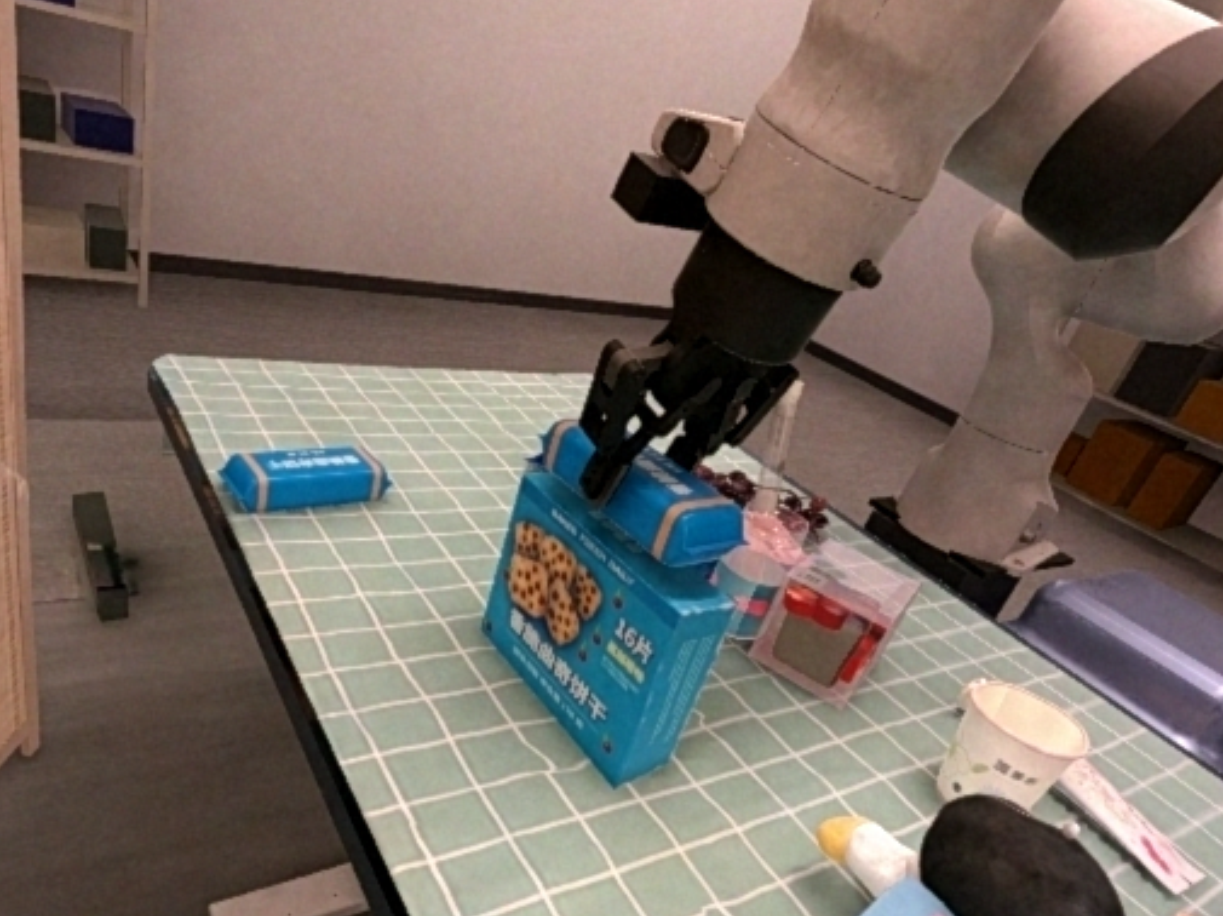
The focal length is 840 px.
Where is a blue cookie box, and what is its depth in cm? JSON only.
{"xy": [616, 636], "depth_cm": 50.8}
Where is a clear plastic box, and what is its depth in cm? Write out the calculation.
Position in the image: (819, 616)
Endpoints: (779, 588), (884, 649)
Apparent size = √((884 − 779)² + (649 − 588)²) = 121 px
Physical size ≈ 9.1 cm
Distance from the camera = focal length × physical size ÷ apparent size = 840 × 9.1 ÷ 121 = 63.2 cm
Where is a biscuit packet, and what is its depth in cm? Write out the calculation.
Position in the image: (681, 529)
Endpoints: (623, 480), (726, 552)
Apparent size = √((726 − 623)² + (552 − 480)²) = 126 px
Physical size ≈ 7.0 cm
Distance from the camera = focal length × physical size ÷ apparent size = 840 × 7.0 ÷ 126 = 46.7 cm
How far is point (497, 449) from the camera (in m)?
0.936
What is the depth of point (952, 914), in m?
0.386
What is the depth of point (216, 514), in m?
0.688
